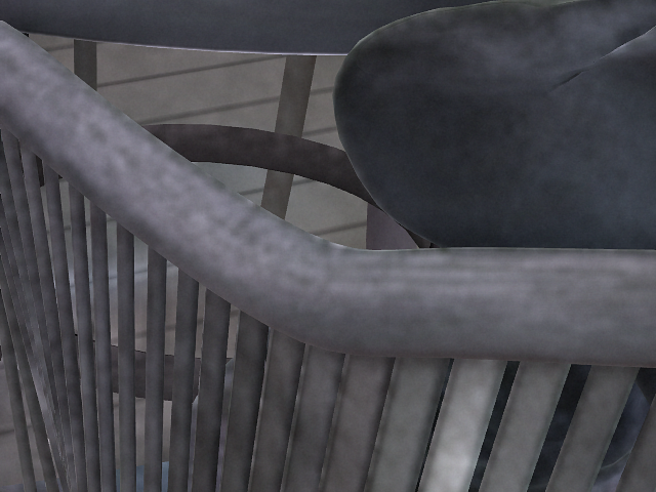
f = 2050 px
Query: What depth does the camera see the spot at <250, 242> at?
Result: I'd say 689 millimeters.
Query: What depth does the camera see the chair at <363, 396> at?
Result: I'd say 683 millimeters.
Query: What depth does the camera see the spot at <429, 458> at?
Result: I'd say 684 millimeters.
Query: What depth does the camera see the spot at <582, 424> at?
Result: I'd say 643 millimeters.
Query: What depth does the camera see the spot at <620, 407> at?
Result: I'd say 636 millimeters.
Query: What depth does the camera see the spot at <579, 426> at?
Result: I'd say 644 millimeters.
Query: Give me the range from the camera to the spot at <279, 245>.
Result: Looks like 681 millimeters.
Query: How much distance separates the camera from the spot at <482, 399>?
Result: Close to 655 millimeters.
